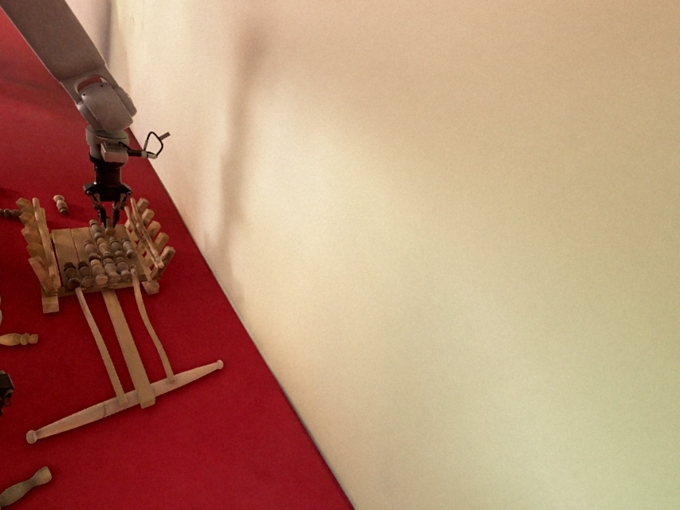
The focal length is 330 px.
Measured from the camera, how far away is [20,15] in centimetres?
58.2

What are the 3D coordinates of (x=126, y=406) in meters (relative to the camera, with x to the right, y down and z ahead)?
(-0.383, 0.269, 0.594)

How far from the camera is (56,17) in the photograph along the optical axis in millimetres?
604

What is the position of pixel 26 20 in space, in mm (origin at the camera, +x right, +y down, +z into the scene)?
(-551, -410, 587)

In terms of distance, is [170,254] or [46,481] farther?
[170,254]

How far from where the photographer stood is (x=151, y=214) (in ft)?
2.869

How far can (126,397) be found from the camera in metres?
0.595

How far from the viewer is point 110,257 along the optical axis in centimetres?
79.2

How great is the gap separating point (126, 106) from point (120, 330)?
1.522 feet

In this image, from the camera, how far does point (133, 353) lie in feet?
2.150

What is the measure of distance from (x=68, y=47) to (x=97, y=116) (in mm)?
120

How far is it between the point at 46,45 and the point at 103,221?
370 mm

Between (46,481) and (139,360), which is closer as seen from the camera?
(46,481)

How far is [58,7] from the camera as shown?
60.2 cm

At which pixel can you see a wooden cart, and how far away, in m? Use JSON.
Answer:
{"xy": [42, 264], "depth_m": 0.642}

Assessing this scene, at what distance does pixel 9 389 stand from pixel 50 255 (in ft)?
1.013

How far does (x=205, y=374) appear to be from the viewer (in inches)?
27.43

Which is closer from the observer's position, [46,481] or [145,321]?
[46,481]
